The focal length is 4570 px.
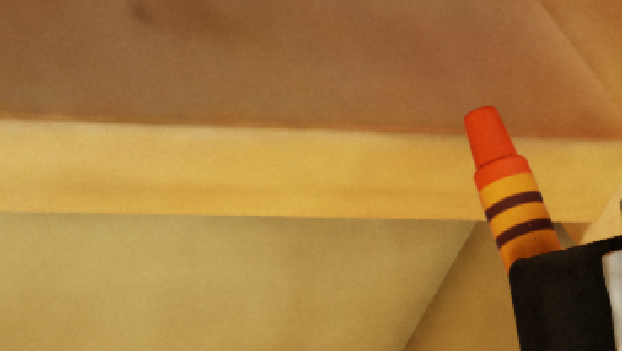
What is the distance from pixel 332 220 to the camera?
77.4cm

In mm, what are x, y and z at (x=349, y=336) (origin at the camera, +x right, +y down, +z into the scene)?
(7, 28, 799)

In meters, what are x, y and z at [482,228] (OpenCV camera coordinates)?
(0.030, 0.009, 0.792)

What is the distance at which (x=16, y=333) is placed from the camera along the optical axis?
0.755 metres

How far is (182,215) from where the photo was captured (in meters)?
0.754

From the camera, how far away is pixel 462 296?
31.35 inches

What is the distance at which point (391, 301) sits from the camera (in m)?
0.798

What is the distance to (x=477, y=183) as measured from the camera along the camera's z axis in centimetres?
69.3

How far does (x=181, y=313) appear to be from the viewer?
30.40 inches

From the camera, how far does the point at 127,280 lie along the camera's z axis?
759mm

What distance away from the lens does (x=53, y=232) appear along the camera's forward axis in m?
0.742

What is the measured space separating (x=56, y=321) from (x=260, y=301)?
0.132ft

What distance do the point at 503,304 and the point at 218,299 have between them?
5.1cm

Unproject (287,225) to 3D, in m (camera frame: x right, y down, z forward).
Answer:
(-0.004, 0.008, 0.769)
